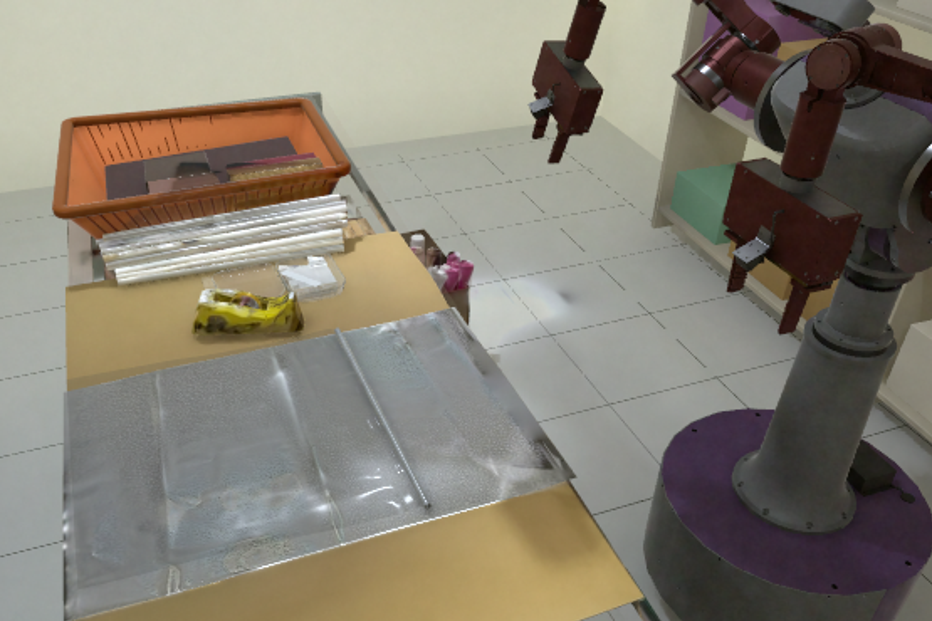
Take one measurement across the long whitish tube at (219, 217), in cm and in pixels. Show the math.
Real size ≈ 44.0 cm
Opposite edges: (102, 238), (340, 196)
Apparent size = sqrt((340 - 102)^2 + (238 - 196)^2) = 242 px
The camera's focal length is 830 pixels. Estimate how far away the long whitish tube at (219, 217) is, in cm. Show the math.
Depth = focal length * real size / apparent size = 830 * 44.0 / 242 = 150.9 cm
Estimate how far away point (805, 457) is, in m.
1.669
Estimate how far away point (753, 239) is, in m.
1.014
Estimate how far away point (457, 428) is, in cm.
118.9
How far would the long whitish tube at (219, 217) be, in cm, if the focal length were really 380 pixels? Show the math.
Depth = focal length * real size / apparent size = 380 * 44.0 / 242 = 69.1 cm
